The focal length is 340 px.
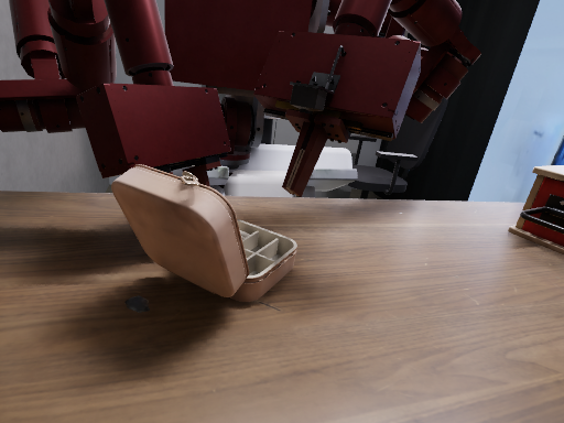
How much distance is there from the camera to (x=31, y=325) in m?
0.24

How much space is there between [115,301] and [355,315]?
0.21m

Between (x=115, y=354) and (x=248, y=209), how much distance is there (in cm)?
29.5

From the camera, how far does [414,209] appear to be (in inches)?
23.73

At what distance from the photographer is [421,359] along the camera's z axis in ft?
0.87

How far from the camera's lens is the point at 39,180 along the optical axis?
138.7 centimetres

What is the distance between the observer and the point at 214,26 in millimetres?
655

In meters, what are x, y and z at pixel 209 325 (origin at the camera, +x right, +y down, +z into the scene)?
(-0.057, 0.091, 0.268)

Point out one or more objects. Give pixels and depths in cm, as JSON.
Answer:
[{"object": "light wooden box", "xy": [554, 172], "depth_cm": 49.7}, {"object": "pink jewelry box", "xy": [197, 216], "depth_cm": 20.9}]

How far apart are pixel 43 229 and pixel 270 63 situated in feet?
1.00

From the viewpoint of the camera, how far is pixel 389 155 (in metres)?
2.07

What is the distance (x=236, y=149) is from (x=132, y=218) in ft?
1.94

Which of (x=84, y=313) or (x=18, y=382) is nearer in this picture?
(x=18, y=382)

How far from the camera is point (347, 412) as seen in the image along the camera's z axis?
21.3 cm

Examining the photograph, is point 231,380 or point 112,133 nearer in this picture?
point 231,380

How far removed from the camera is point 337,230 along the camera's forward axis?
0.47 metres

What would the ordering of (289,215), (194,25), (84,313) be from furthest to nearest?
1. (194,25)
2. (289,215)
3. (84,313)

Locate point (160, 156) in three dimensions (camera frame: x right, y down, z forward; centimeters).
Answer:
(-11.3, -5.1, 31.3)
